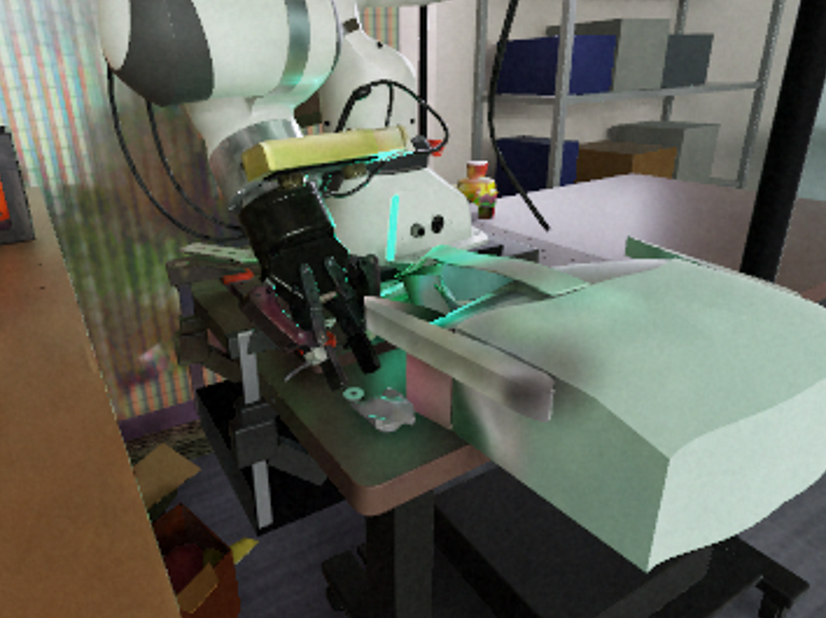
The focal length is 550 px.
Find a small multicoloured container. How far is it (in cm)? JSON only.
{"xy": [472, 185], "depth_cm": 99.0}
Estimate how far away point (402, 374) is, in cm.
50.4
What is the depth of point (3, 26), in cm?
114.5
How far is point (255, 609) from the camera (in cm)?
115.4
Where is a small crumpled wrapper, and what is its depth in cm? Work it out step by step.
Position in the image: (386, 406)
Endpoints: (365, 419), (410, 401)
Size in pixels = sqrt((410 - 365)^2 + (419 - 401)^2) = 48 px
True size ≈ 3.9 cm
Depth = focal length * true size / size in pixels = 550 * 3.9 / 48 = 44.7 cm
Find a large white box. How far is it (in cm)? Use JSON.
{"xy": [682, 409], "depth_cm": 29.3}
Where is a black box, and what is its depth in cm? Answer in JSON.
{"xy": [22, 229], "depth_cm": 68.3}
